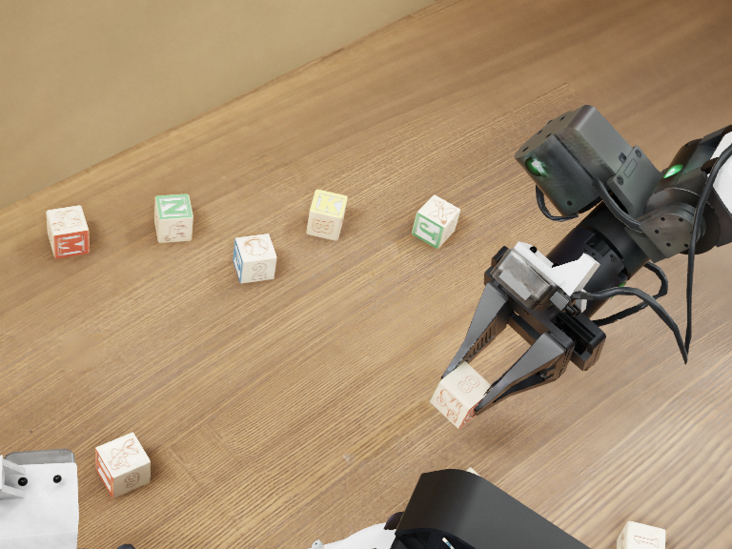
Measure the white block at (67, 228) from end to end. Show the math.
Actual span ≈ 4.2 cm
Edges: (64, 207), (72, 256)
Apparent span = √((72 - 64)² + (256 - 207)²) = 50 px
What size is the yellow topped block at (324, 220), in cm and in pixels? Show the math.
Actual span ≈ 4.1 cm
Edges: (321, 237), (331, 192)
Apparent span = √((331 - 321)² + (237 - 192)²) = 46 px
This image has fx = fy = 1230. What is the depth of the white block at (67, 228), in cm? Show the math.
Depth = focal length × actual span / apparent span = 1230 × 4.2 / 50 = 103.3 cm
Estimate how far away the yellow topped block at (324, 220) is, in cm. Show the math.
Depth = focal length × actual span / apparent span = 1230 × 4.1 / 46 = 109.6 cm
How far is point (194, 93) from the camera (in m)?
1.176
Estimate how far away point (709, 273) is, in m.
1.159
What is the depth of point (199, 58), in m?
1.148
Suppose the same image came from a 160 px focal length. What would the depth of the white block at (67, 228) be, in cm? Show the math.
Depth = focal length × actual span / apparent span = 160 × 4.2 / 50 = 13.4 cm
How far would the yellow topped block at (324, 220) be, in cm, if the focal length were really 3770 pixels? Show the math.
Depth = focal length × actual span / apparent span = 3770 × 4.1 / 46 = 336.0 cm
